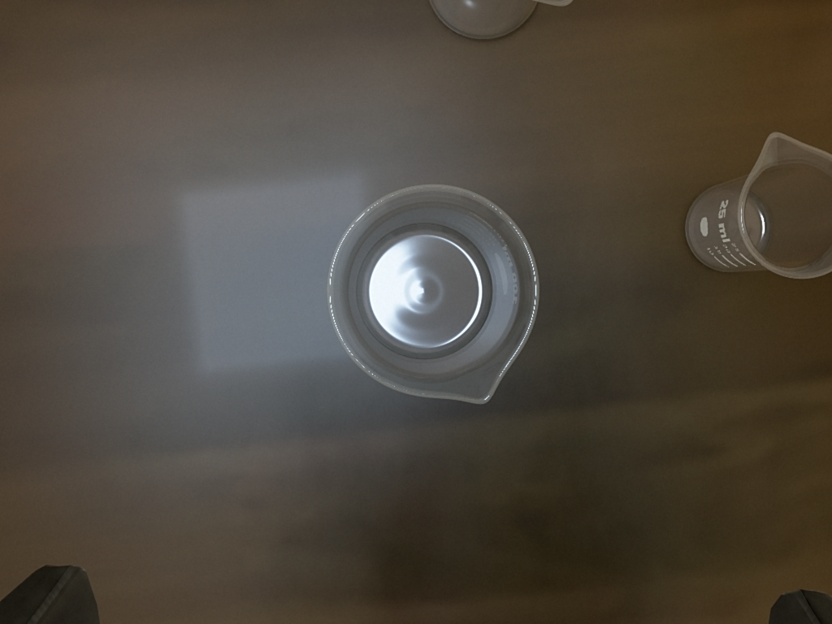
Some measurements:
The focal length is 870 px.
How far ahead of the fingertips, along the approach axis, is the clear glass beaker at (439, 294) (cm)? Spell it out.
twenty centimetres
Measured only along the gripper's pointing direction, how far away from the fingertips is the smallest clear glass beaker at (766, 207) (cm)? Spell it out.
twenty-two centimetres
What is the distance between the camera and the surface at (758, 364) (cm)? Spell it out.
thirty-two centimetres
fingers to the surface at (255, 159) how far
Use cm. Spell it out.
twenty-four centimetres
Where does the smallest clear glass beaker at (766, 207) sit laterally compared with the fingertips (cm)? Spell it out.
right by twelve centimetres
Side of the surface at (84, 555) with respect to the end effector: left or right?
left
